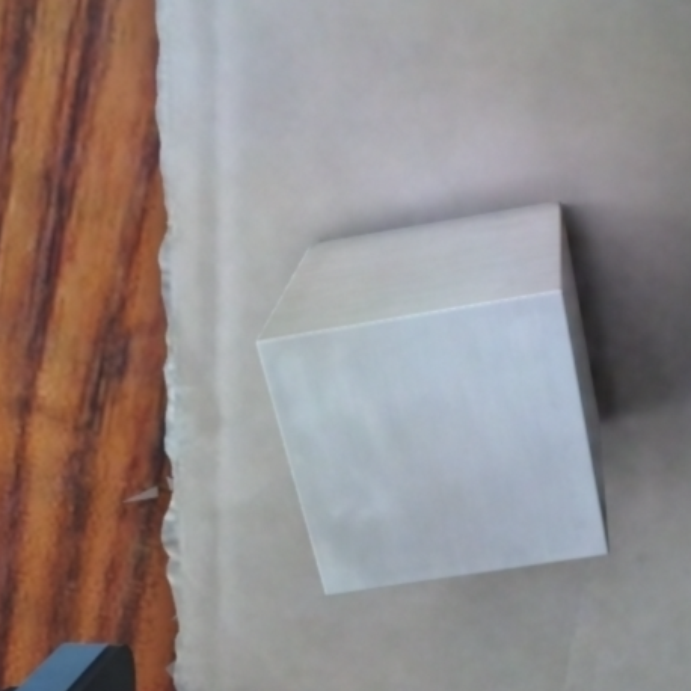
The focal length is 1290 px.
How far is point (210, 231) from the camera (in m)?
0.304
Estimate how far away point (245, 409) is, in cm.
32.0
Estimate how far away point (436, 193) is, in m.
0.297
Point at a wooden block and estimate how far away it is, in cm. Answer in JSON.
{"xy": [371, 338], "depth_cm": 24.4}
